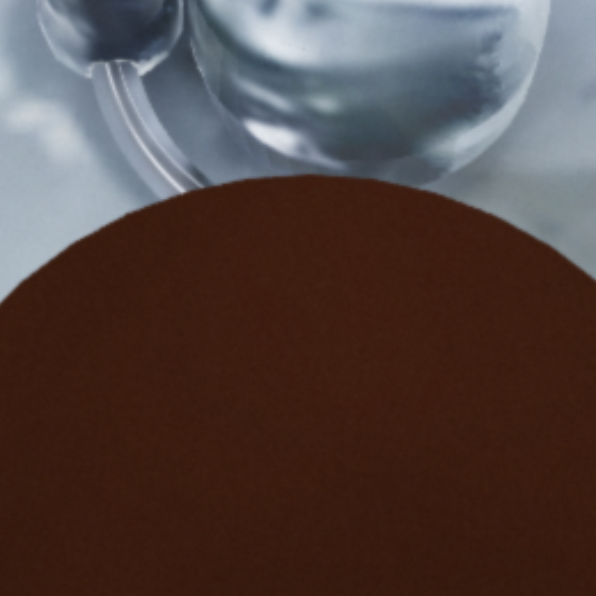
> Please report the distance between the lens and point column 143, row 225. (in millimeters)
108
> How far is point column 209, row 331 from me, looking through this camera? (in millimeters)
105
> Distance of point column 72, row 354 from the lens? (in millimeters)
104
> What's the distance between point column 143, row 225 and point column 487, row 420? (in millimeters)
33
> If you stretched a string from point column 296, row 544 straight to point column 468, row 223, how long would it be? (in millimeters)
31
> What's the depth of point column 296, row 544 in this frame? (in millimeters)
98
